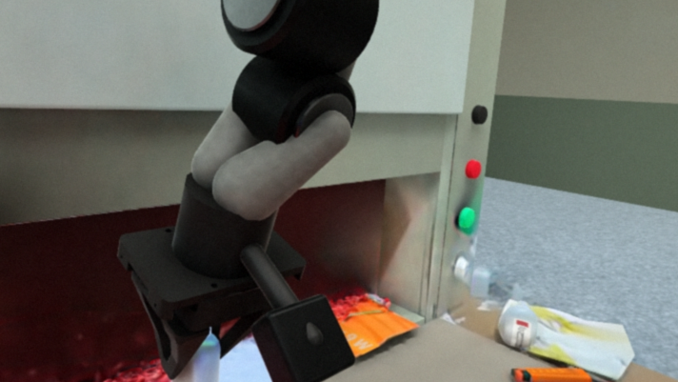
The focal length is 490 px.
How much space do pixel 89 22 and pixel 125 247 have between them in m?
0.14

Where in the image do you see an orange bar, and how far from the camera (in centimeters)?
(583, 377), 53.2 centimeters

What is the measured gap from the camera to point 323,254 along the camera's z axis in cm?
62.9

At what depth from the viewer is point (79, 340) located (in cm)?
43.5

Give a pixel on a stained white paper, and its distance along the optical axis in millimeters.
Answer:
(566, 339), 643 millimeters

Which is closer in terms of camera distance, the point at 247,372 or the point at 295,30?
the point at 295,30

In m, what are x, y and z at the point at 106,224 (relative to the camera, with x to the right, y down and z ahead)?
(-0.208, 0.030, 0.432)

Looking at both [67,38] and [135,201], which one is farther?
[135,201]

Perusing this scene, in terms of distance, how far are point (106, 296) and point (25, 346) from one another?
0.07 m

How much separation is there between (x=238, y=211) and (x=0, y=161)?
15.8 centimetres

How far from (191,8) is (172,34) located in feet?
0.08

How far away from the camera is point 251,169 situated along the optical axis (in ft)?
0.85

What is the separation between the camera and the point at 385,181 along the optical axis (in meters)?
0.69

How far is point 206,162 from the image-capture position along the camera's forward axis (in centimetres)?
27.3

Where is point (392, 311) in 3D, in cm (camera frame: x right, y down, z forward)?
(7.3, 16.4, 66.1)

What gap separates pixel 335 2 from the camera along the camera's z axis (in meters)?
0.23

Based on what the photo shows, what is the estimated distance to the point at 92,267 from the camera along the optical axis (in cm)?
43.1

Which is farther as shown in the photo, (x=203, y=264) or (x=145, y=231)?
(x=145, y=231)

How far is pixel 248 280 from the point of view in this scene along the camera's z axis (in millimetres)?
289
